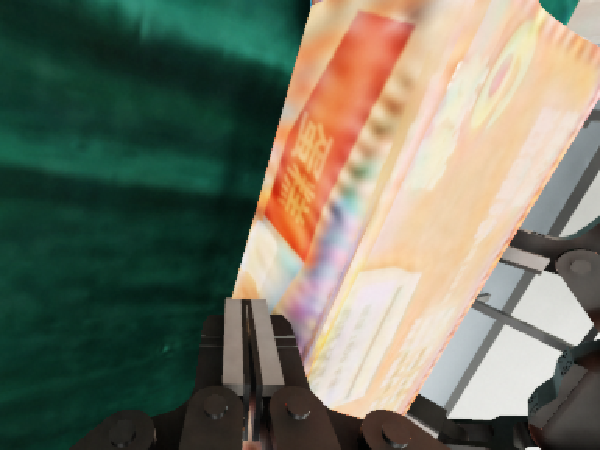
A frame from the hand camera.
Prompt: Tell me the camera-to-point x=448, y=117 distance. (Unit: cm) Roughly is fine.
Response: 9 cm

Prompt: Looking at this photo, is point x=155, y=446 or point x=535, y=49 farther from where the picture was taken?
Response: point x=535, y=49

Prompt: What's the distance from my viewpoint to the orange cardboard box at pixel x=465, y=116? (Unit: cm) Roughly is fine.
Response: 9 cm

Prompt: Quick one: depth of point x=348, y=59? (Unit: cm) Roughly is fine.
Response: 9 cm

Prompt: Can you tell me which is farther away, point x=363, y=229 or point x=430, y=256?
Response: point x=430, y=256

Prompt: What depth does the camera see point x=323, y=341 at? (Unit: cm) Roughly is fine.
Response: 10 cm

